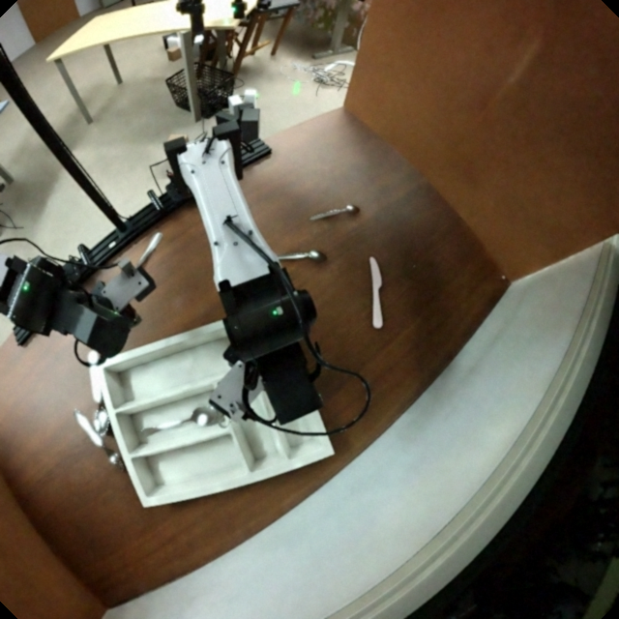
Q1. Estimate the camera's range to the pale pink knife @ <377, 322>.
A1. 65.9 centimeters

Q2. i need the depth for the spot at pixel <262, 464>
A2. 53.8 centimeters

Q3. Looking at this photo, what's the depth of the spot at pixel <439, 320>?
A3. 69.2 centimeters

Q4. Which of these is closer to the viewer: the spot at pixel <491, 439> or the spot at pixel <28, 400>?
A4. the spot at pixel <491, 439>

